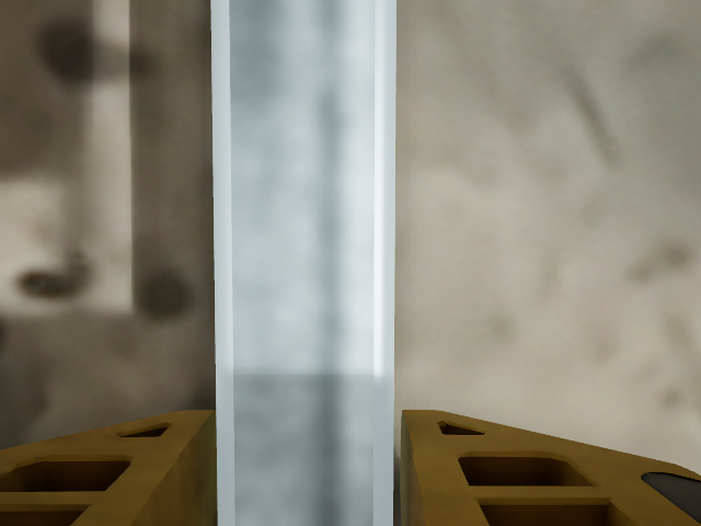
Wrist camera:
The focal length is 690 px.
Estimate the distance from the camera to the point at [248, 52]. In cm, please. Write numbers in words.

seven centimetres

Depth estimate for the point at [234, 514], please. In cm, please. Write numbers in words.

eight centimetres

Estimate depth: the point at [150, 423]. In cm, please. Write numbers in words.

eight centimetres

how far between the point at [315, 424] and the point at [301, 44]
In cm, please. Write numbers in words.

four centimetres

